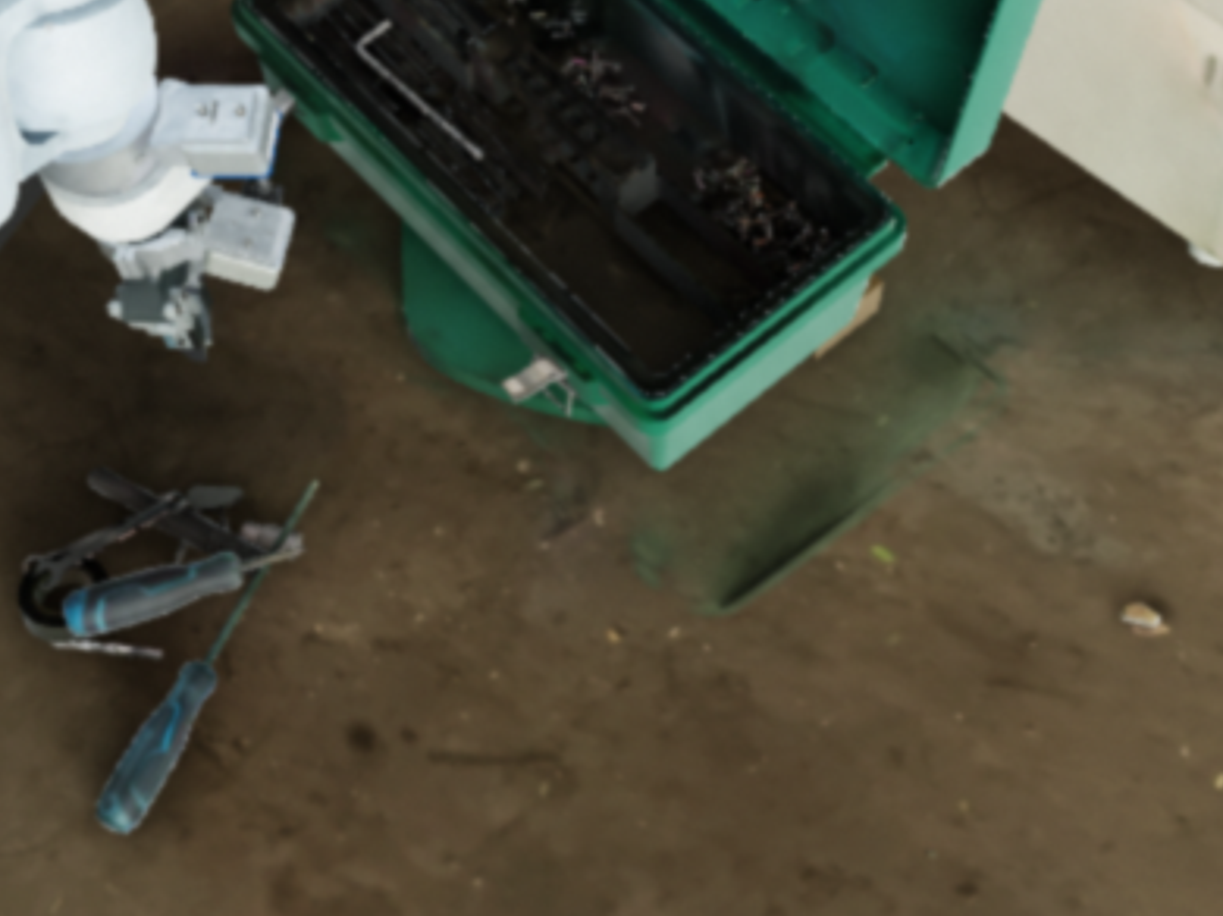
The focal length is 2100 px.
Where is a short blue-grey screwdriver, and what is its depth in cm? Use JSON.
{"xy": [117, 594], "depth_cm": 132.4}
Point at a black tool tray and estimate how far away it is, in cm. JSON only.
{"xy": [704, 208], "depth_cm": 143.2}
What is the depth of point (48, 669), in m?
1.348
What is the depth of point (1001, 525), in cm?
141.2
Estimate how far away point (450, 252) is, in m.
1.479
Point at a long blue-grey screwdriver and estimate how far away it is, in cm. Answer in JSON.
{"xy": [180, 713], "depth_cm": 130.4}
